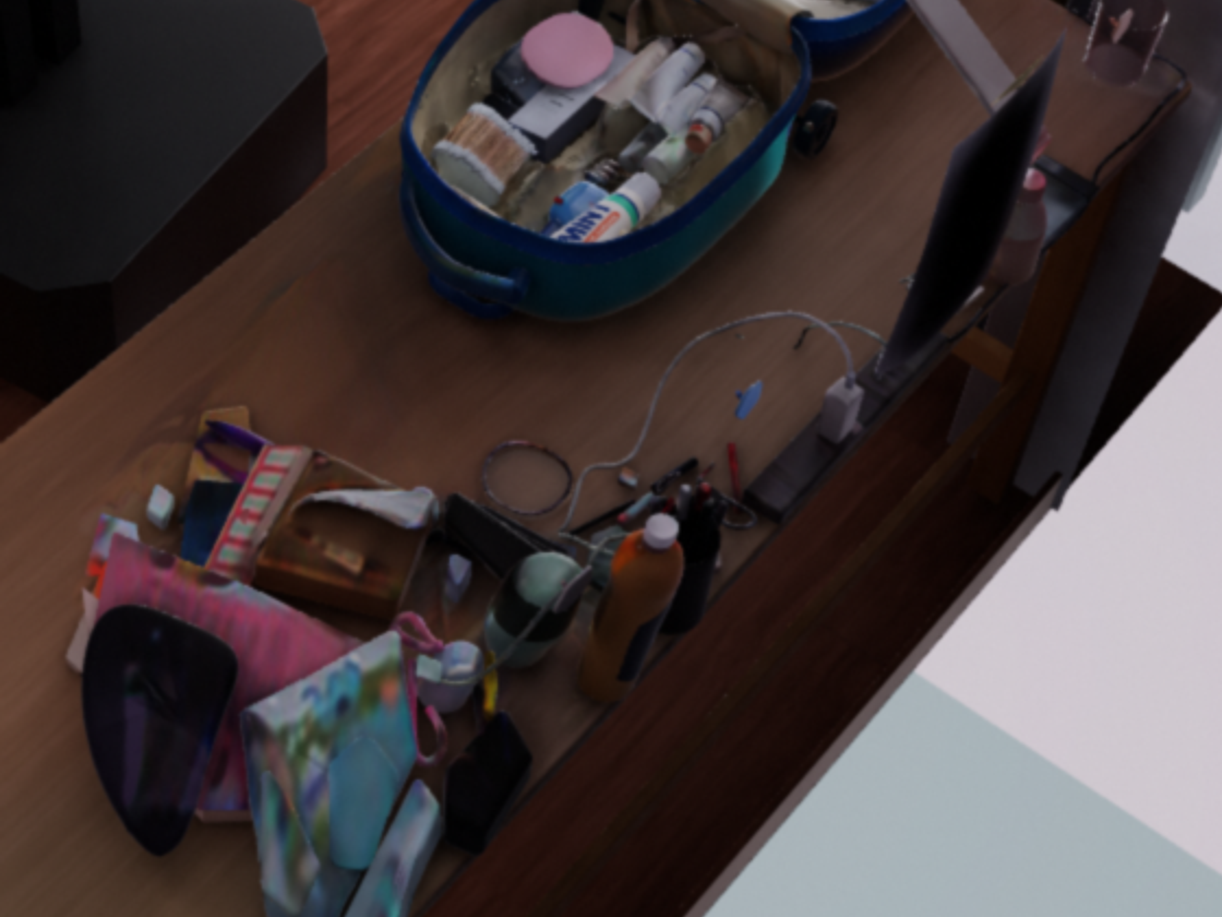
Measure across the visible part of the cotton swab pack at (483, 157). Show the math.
True span: about 7.3 cm
Edges: (451, 131), (510, 179)
Span in the image = sqrt((510 - 451)^2 + (179 - 131)^2) = 76 px
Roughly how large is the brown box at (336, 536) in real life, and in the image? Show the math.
True span: about 12.6 cm
Edges: (279, 514), (414, 567)
Span in the image = sqrt((414 - 279)^2 + (567 - 514)^2) = 145 px
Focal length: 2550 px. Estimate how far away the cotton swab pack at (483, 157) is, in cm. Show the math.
Distance from the camera = focal length * true span / span in the image = 2550 * 7.3 / 76 = 244.9 cm
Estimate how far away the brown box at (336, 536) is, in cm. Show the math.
Distance from the camera = focal length * true span / span in the image = 2550 * 12.6 / 145 = 221.6 cm
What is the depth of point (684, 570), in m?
2.197
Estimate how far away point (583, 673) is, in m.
2.215
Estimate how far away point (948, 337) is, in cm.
252.0
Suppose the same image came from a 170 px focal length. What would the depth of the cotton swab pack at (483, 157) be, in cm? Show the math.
Distance from the camera = focal length * true span / span in the image = 170 * 7.3 / 76 = 16.3 cm
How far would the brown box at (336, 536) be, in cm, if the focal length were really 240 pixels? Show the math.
Distance from the camera = focal length * true span / span in the image = 240 * 12.6 / 145 = 20.9 cm
